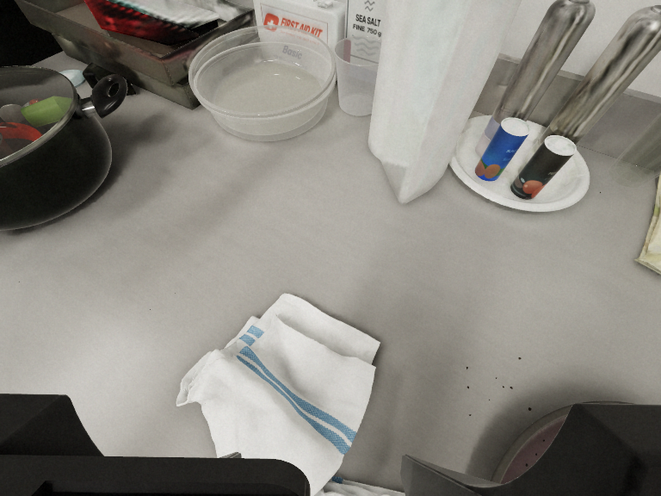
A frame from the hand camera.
Calculate the distance from the steel grinder @ (552, 52) to the clear plastic bowl @ (255, 74). (Unit: mm) Leave out the unit.

505

Depth estimate for the steel grinder @ (552, 52), please. (Unit: mm) Leave out the unit.

362

If you stretched a string from the crumpled white towel @ (274, 387) straight to the small black cylinder @ (543, 158), how long would it be? (Unit: mm) Leave out the unit.

449

The small black cylinder @ (543, 158) — depth? (Unit: mm) Leave out the unit.

404

How much deeper does the clear plastic bowl @ (255, 74) sit in the image than the black pot @ (26, 191)? (Unit: mm) Leave out the unit.

227

Which is farther out, the paper towel roll @ (424, 118) or the crumpled white towel @ (274, 387)?

paper towel roll

Could you check which is nearer to the camera, point (434, 85) or point (520, 151)?

point (434, 85)

In terms of distance to the camera, which is greater: point (392, 327) or point (423, 203)?

point (423, 203)

